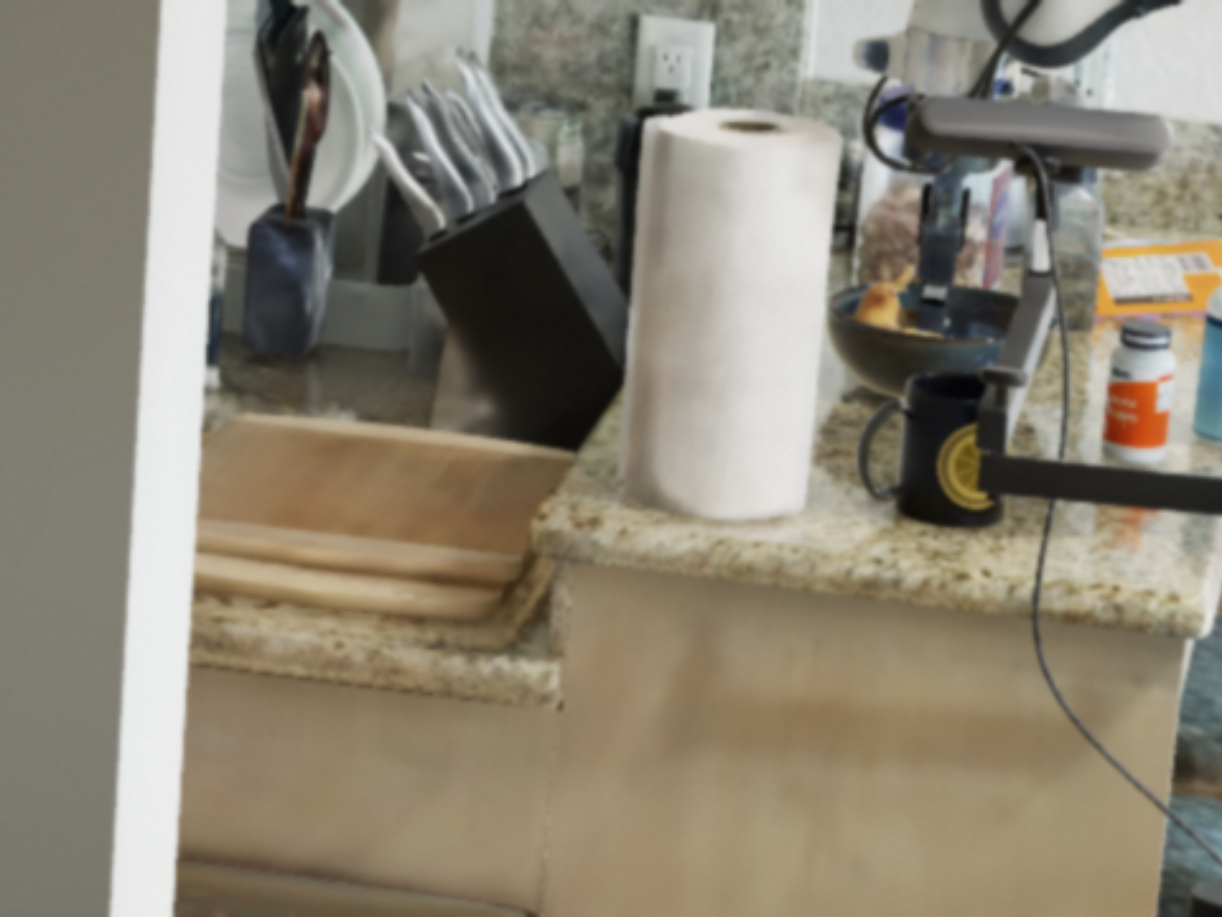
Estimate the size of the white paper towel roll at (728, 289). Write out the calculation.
Actual size ~ 30.4 cm
Edge pixels: (707, 519), (745, 109)
Size in pixels = sqrt((745 - 707)**2 + (519 - 109)**2) = 412 px
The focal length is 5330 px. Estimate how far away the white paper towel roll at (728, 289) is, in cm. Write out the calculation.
Distance from the camera = focal length * actual size / size in pixels = 5330 * 30.4 / 412 = 393.3 cm
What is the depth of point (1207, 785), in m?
4.648
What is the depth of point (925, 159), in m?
3.909
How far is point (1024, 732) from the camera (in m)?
3.915
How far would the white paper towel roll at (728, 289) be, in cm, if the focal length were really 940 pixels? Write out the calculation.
Distance from the camera = focal length * actual size / size in pixels = 940 * 30.4 / 412 = 69.4 cm
